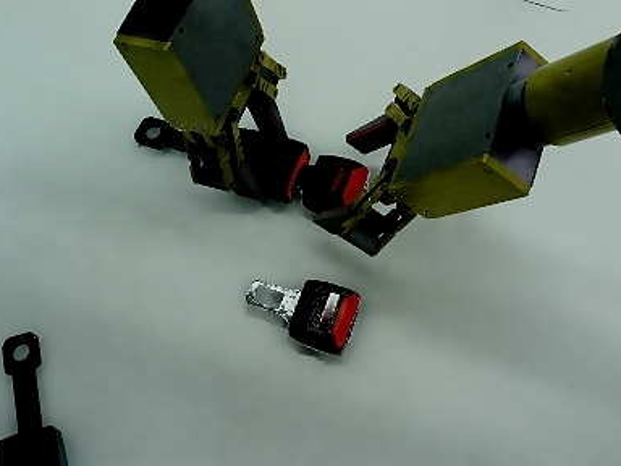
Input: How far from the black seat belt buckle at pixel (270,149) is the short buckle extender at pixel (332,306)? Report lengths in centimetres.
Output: 15cm
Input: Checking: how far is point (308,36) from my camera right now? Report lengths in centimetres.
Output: 72cm
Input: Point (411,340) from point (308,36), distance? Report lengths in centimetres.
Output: 31cm
